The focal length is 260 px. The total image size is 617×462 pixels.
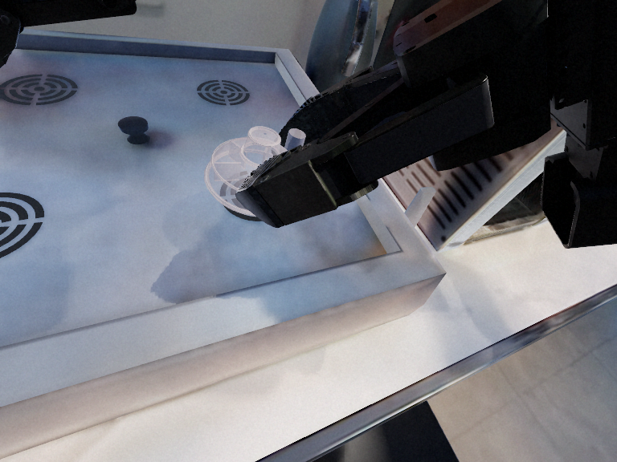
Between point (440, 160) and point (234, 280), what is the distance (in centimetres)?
16.4

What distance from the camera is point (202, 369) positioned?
0.21 metres

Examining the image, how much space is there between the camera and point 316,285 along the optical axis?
19.8 cm

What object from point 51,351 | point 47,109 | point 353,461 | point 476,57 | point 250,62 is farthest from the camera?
point 353,461

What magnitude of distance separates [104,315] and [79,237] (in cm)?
7.4

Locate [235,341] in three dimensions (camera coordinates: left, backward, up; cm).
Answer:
(4.9, -17.5, -7.5)

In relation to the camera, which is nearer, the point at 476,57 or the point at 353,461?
the point at 476,57

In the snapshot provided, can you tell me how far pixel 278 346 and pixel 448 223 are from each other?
33.6cm

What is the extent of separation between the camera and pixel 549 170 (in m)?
0.17

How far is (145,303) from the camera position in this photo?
0.603 feet

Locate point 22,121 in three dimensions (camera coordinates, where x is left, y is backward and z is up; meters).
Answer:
(0.295, -0.267, 0.113)

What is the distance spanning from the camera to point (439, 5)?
5.20 inches

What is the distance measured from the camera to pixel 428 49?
93 mm

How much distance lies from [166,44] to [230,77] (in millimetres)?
105

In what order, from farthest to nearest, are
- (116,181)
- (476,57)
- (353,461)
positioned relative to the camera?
(353,461) > (116,181) > (476,57)

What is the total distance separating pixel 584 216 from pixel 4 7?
291 mm

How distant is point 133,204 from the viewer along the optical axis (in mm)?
232

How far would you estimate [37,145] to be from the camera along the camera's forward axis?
0.25m

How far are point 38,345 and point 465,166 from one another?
470 mm

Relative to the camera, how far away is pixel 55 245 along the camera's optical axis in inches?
7.76

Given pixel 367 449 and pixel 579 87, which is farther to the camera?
pixel 367 449

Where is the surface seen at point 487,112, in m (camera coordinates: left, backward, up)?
(-0.065, -0.095, 0.043)

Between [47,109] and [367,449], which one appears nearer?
[47,109]
